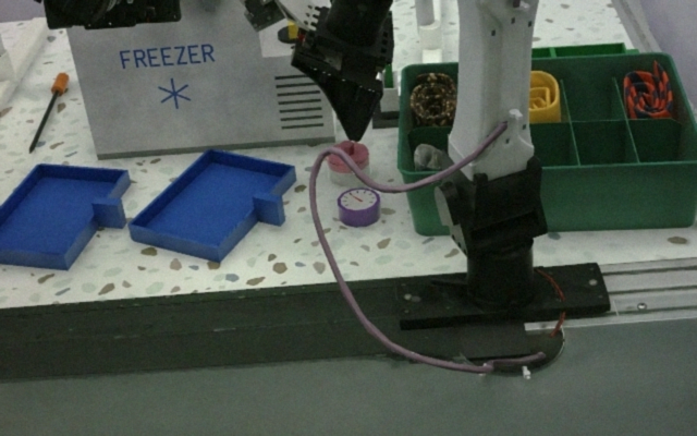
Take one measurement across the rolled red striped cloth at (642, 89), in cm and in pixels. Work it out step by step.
Actual size ≈ 5.0 cm
Edges: (624, 90), (670, 89)
Size in the image = sqrt((670 - 624)^2 + (90 - 89)^2) = 46 px
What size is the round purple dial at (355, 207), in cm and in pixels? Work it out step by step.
Actual size ≈ 4.6 cm
Edges: (337, 210), (380, 205)
Size in the image = sqrt((380 - 337)^2 + (210 - 205)^2) = 43 px
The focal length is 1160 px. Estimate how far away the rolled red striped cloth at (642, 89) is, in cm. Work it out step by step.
Depth = focal length * actual size / size in the image = 1160 * 5.0 / 46 = 126.1 cm
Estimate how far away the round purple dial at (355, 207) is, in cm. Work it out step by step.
Depth = focal length * actual size / size in the image = 1160 * 4.6 / 43 = 124.1 cm
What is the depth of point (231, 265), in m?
1.198
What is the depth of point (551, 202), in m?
1.170
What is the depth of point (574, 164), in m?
1.221
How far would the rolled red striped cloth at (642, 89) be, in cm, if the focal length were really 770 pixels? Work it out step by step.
Depth = focal length * actual size / size in the image = 770 * 5.0 / 46 = 83.7 cm
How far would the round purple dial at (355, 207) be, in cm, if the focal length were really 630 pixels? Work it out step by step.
Depth = focal length * actual size / size in the image = 630 * 4.6 / 43 = 67.4 cm
